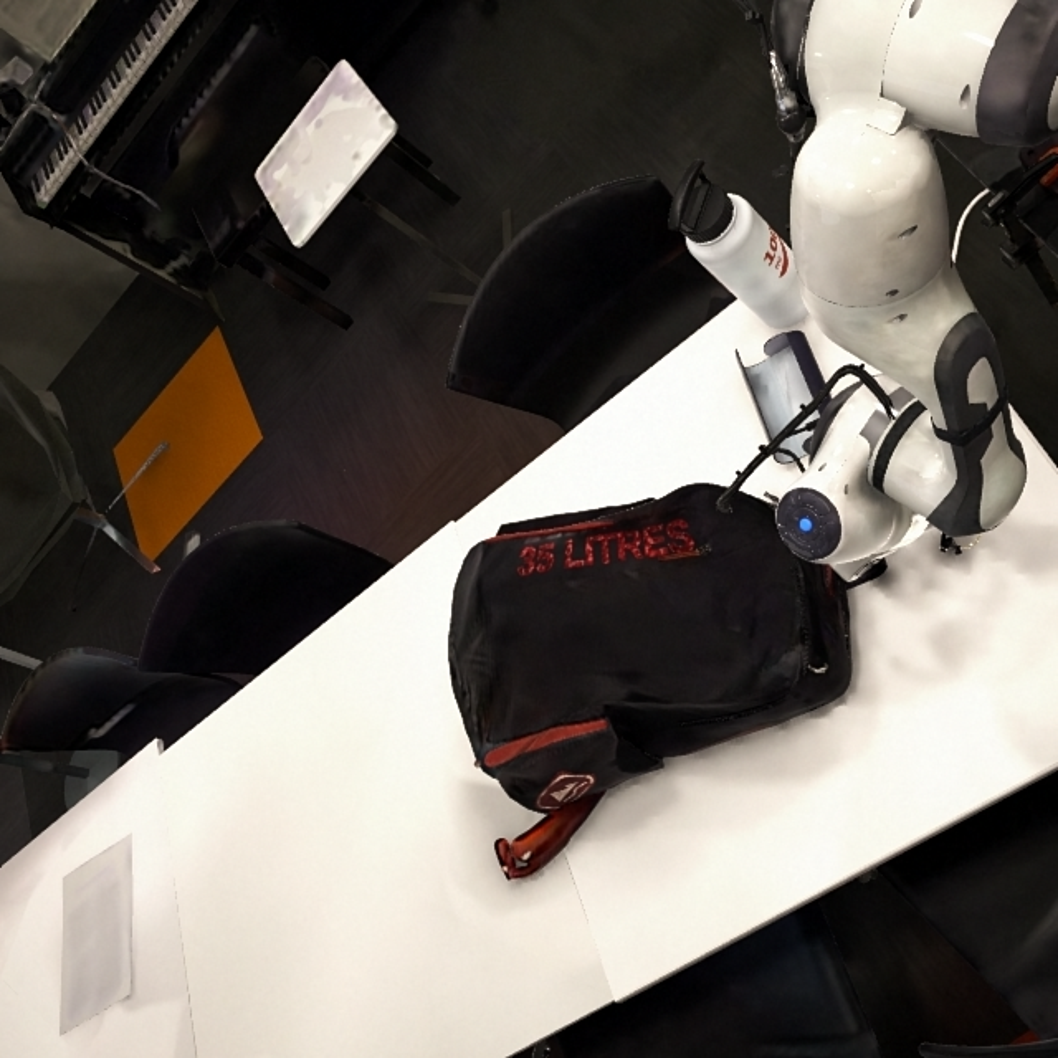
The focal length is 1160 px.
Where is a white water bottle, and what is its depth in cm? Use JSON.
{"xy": [741, 245], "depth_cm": 140.9}
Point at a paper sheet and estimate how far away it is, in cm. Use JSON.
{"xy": [106, 895], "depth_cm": 210.5}
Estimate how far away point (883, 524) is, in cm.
107.2
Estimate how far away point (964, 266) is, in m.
2.25
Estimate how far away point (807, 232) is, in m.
0.80
